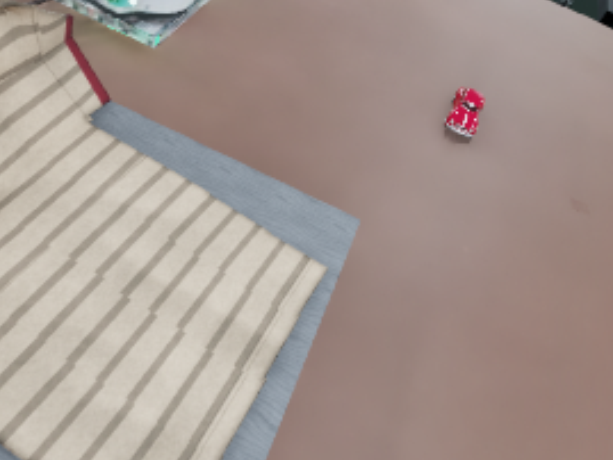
Prompt: What's the range from the camera to the surface at (263, 162)? Report lengths in centimeters.
Response: 83.0 cm

Prompt: Could you estimate how far the surface at (67, 240) is from the camera? Report lengths in centimeters.
Response: 55.2 cm

Prompt: What's the camera's distance to the surface at (386, 228)? Report lengths in centimeters.
Response: 82.1 cm

